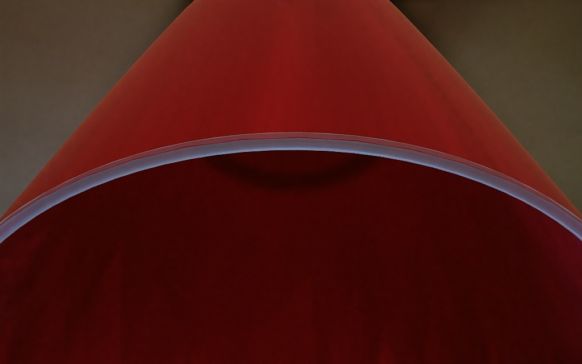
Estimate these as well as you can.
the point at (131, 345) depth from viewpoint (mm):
112
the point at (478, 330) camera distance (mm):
108
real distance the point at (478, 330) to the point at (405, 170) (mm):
43
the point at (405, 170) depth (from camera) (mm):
142
